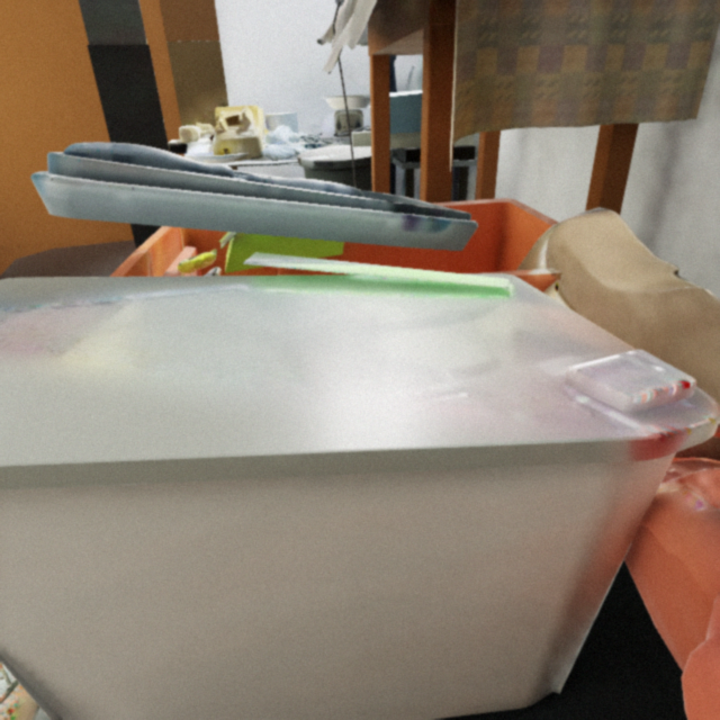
How far into the scene is the bright green strip at (x=423, y=277), counting from the camera? Tell me briefly. Depth: 297 millimeters.
What distance is pixel (x=487, y=389) from the camera at? Tell me briefly. The depth is 194 millimeters.
Where along the depth axis is the yellow plastic housing at (x=235, y=128), counting from the camera? Tell me briefly. 1339 millimeters from the camera.
Next, the distance between pixel (x=538, y=681) and the bright green strip at (x=423, y=277). Tell me briefly. Around 233 millimeters.
farther from camera: pixel (x=386, y=188) or pixel (x=422, y=208)? Tell me briefly. My answer is pixel (x=386, y=188).
Quick sanity check: pixel (x=538, y=681) more than 580 millimeters out from the camera? Answer yes or no. No.
If you measured from the camera, would pixel (x=354, y=647) or pixel (x=574, y=537) be closer? Tell me briefly. Going with pixel (x=574, y=537).
